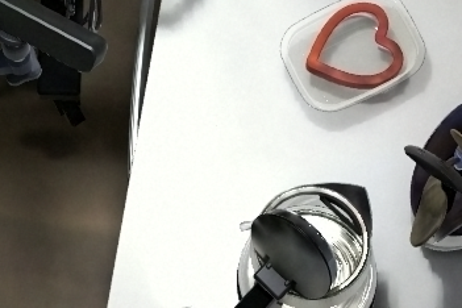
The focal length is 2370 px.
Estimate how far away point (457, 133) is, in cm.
242.0
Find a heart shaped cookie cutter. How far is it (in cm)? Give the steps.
Location: (394, 48)
Endpoints: (322, 28), (401, 67)
Span in the image = sqrt((401 - 322)^2 + (67 - 28)^2) = 88 px
True span ≈ 10.0 cm
Distance = focal length * true span / span in the image = 2370 * 10.0 / 88 = 269.3 cm
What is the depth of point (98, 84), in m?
3.739
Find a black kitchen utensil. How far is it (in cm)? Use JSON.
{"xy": [433, 162], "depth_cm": 238.7}
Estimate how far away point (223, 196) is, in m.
2.735
